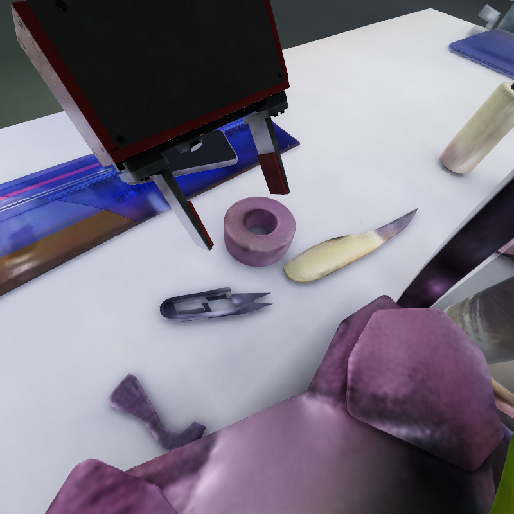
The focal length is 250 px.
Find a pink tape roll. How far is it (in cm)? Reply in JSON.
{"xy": [284, 230], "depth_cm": 28.5}
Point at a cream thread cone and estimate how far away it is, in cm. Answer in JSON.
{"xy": [509, 103], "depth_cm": 34.0}
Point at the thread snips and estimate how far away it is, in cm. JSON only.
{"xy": [241, 309], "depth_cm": 25.6}
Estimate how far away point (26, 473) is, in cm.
18.4
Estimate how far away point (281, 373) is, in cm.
23.9
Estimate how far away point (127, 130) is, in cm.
15.0
